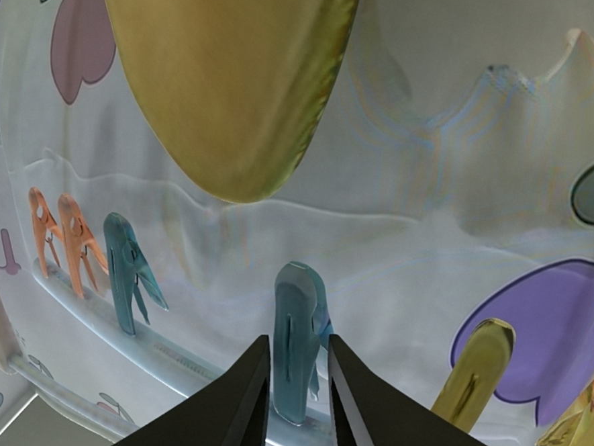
the clothes hanger at column 129, row 330 distance from lens ... 153 mm.
z offset point column 72, row 261 from point column 196, row 172 ... 92 mm.
point column 123, row 420 distance from lens ... 192 mm.
the clothes hanger at column 129, row 330 / point column 291, row 400 distance ... 94 mm.
farther from camera (point column 274, row 442 vs point column 204, row 362) ... Point column 204, row 362.
depth to point column 307, row 277 ... 98 mm.
Distance (point column 274, row 442, point column 204, row 362) ... 49 mm.
